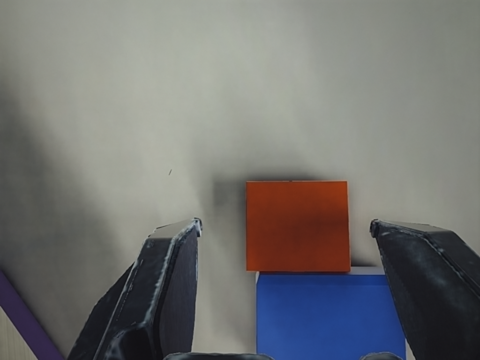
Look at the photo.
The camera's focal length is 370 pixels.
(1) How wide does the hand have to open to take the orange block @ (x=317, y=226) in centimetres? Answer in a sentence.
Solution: The breadth of the orange block @ (x=317, y=226) is about 3.2 cm.
